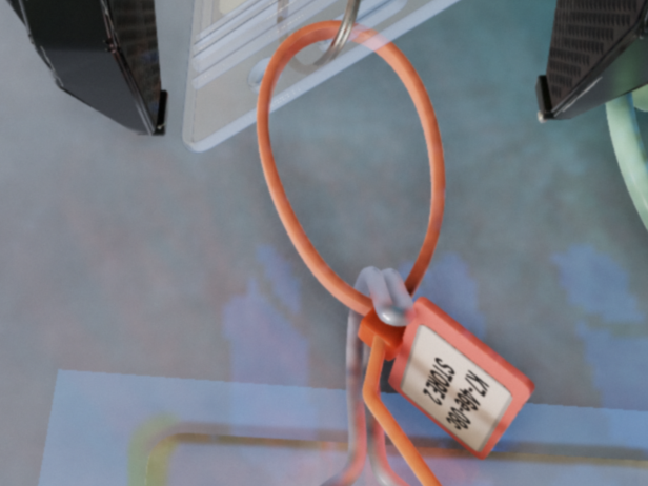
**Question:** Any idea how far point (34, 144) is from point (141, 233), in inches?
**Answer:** That's roughly 0.9 inches.

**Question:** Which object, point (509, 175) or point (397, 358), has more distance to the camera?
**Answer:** point (509, 175)

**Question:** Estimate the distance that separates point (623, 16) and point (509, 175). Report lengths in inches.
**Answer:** Around 2.5 inches.

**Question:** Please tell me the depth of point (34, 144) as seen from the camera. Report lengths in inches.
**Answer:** Looks like 5.9 inches.

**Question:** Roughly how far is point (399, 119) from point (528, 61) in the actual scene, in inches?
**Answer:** Straight line: 1.2 inches.

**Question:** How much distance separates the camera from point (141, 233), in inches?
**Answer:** About 5.6 inches.

